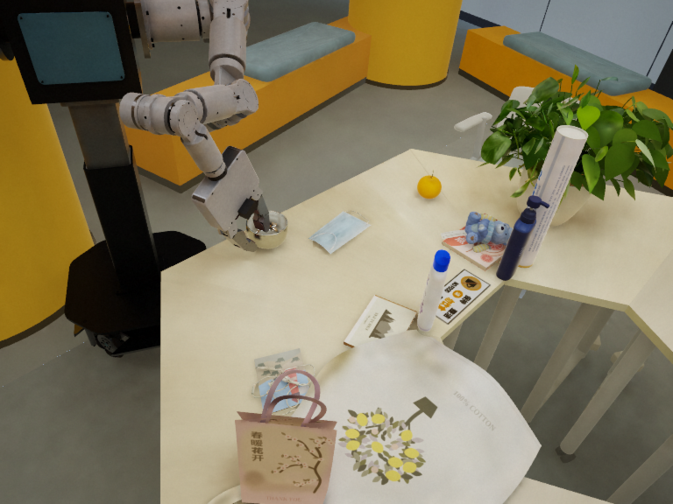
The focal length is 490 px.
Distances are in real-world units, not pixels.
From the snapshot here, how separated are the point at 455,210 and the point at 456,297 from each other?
1.253ft

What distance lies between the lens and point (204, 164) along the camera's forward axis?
973mm

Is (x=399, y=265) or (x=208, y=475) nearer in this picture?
(x=208, y=475)

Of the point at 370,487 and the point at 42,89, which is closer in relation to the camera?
the point at 370,487

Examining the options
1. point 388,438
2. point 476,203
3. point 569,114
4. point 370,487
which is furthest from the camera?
point 476,203

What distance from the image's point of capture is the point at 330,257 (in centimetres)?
131.5

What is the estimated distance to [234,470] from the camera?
0.868 m

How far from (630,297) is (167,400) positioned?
115.1cm

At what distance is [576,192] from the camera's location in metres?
1.352

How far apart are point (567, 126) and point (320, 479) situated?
36.50 inches

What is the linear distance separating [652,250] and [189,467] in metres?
1.363

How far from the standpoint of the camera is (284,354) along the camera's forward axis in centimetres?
106.0

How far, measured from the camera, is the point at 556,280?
1.304 metres

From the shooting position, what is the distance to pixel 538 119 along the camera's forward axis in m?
1.269

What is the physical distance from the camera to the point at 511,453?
91.1 cm

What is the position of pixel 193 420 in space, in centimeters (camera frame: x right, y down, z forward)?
(-27.3, 32.1, 93.5)

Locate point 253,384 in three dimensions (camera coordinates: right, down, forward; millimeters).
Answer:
(-168, 269, 995)
